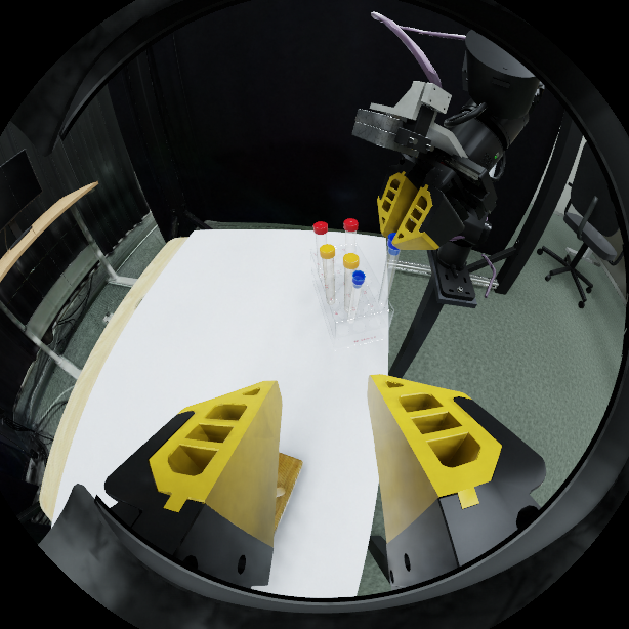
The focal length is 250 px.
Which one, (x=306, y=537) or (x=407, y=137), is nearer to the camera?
(x=407, y=137)

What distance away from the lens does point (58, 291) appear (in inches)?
38.28

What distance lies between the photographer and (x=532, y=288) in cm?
121.4

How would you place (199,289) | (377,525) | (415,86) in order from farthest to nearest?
1. (377,525)
2. (199,289)
3. (415,86)

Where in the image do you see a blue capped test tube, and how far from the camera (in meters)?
(393, 261), 0.241 meters

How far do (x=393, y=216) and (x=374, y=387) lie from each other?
18.3 centimetres

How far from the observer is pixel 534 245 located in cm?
88.3

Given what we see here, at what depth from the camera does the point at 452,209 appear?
16.9cm

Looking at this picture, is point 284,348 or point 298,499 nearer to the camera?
point 298,499

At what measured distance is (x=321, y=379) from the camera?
332 mm

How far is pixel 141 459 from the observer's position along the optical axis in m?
0.041

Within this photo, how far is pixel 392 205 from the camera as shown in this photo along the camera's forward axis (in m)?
0.204

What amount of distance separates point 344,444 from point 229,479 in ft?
0.885

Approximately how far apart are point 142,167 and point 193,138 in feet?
1.105

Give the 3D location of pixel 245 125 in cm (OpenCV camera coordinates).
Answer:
(-35.5, -96.9, 98.4)

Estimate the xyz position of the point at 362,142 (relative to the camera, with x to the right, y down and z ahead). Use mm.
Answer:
(224, -807, 962)

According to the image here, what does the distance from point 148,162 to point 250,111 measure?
676 millimetres

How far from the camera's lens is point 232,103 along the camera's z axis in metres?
0.880
